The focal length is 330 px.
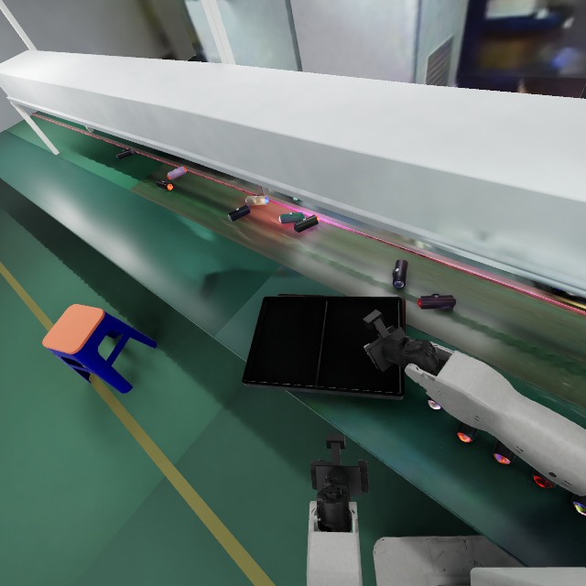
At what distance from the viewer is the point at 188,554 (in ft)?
4.812

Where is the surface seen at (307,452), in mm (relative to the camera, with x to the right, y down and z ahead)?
(68, 770, 1605)

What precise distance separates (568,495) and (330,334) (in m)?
0.672

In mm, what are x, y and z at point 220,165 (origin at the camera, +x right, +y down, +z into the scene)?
(-241, -423, 1103)

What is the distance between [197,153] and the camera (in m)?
1.170

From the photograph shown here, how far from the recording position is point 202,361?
2.048m

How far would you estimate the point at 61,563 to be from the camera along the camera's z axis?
1.558m

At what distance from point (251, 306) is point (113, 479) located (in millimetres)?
1294

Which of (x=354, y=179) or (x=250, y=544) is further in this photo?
(x=250, y=544)

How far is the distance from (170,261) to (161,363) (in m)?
0.863

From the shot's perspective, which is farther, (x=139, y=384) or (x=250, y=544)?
(x=139, y=384)

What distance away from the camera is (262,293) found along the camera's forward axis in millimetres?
1301

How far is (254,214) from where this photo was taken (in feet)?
5.275

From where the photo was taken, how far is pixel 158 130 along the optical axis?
1.230 meters

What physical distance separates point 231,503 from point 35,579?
972mm

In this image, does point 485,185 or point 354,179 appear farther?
point 354,179

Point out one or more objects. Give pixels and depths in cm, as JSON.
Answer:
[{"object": "black light", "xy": [440, 299], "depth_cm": 106.4}]

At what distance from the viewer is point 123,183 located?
6.863ft
